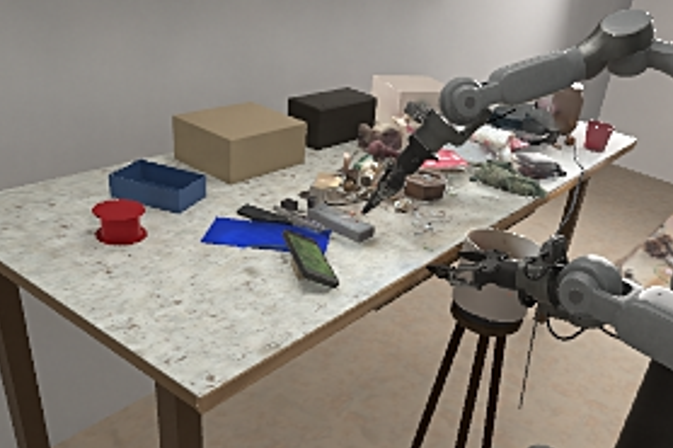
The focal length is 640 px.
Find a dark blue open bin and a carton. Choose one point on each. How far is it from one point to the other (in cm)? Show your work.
Dark blue open bin: pixel (144, 177), depth ≈ 144.0 cm
Carton: pixel (204, 146), depth ≈ 149.6 cm
Gap across the image ≈ 14.3 cm
Depth gap = 149.6 - 144.0 = 5.6 cm
Distance = √(gap across the image² + depth gap²) = √(14.3² + 5.6²) = 15.4 cm
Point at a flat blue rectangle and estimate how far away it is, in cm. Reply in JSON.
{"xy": [277, 243], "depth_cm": 128.8}
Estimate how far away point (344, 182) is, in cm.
155.4
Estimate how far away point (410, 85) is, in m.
2.030
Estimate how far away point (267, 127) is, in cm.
155.2
